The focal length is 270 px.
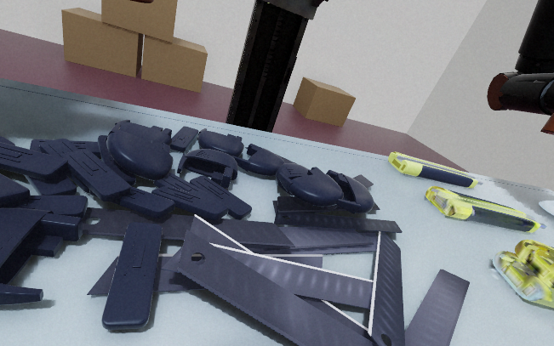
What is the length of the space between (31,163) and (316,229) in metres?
0.149

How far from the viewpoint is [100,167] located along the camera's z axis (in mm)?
130

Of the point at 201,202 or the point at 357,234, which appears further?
the point at 357,234

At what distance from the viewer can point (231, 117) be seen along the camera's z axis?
78.6 centimetres

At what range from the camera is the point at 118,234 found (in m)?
0.112

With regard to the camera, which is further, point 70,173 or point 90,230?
point 70,173

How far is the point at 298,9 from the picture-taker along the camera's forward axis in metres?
0.658

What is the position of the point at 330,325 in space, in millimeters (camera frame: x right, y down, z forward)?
(20, 60, 102)

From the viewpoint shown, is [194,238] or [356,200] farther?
[356,200]

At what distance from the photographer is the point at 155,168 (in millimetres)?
147

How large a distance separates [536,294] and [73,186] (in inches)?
10.78

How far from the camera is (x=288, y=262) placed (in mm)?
122

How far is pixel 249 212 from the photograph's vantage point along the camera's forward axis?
15.6 cm

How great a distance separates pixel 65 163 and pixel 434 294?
0.204 metres

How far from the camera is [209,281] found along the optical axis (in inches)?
3.69

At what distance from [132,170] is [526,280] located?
0.256 meters

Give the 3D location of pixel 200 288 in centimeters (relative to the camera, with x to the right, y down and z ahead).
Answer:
(-3.1, 4.7, 10.4)
